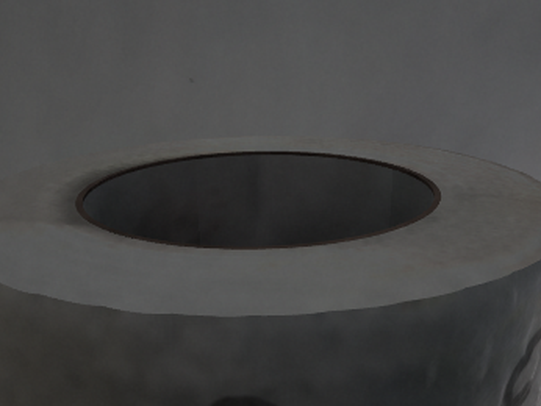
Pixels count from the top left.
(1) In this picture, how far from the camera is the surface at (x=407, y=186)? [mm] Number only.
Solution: 94
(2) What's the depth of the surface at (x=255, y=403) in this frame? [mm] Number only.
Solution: 49
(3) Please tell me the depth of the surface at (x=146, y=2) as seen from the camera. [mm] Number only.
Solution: 356
